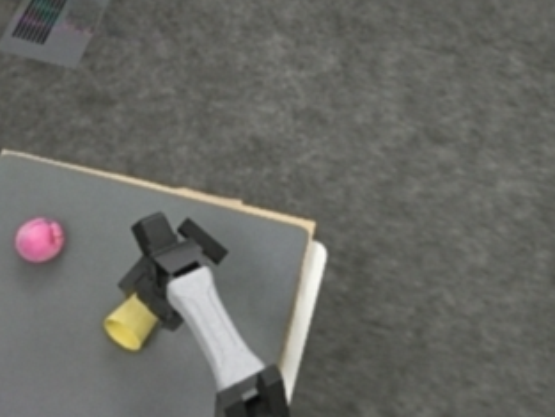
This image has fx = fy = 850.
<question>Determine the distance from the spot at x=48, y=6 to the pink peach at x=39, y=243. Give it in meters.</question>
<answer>About 1.53 meters apart.</answer>
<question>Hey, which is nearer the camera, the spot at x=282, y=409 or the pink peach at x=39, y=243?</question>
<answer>That's the spot at x=282, y=409.</answer>
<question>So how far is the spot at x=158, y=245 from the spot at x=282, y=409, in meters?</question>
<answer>Estimated: 0.31 meters.</answer>
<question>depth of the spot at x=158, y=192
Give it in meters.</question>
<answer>Its depth is about 1.69 meters.</answer>
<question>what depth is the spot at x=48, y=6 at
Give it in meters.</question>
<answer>Roughly 2.83 meters from the viewpoint.</answer>
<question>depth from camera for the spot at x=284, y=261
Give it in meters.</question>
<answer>About 1.66 meters from the camera.</answer>
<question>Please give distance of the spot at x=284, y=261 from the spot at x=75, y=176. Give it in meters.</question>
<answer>My estimate is 0.44 meters.</answer>
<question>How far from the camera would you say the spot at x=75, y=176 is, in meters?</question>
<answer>Roughly 1.69 meters from the viewpoint.</answer>
